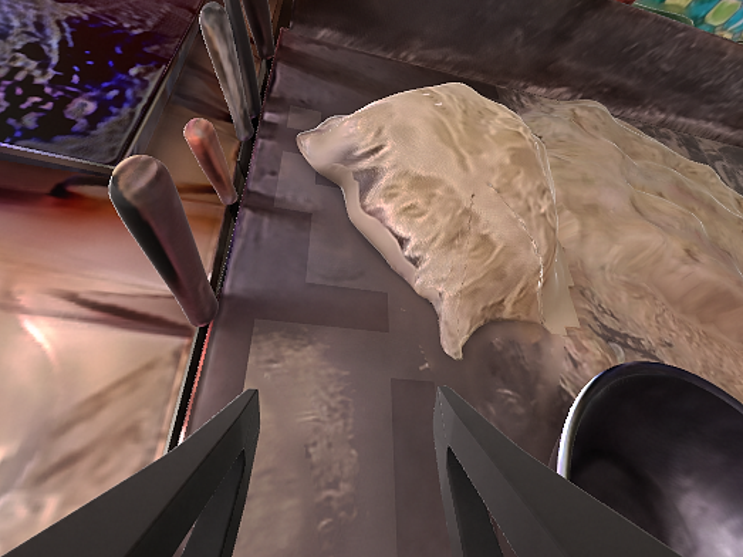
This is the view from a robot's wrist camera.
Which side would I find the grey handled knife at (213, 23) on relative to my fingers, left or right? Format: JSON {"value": "left"}
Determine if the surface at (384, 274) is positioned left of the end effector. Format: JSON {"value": false}
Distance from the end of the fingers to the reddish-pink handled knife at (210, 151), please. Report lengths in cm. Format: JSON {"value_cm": 20.3}
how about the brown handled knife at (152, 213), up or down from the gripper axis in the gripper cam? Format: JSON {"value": "up"}
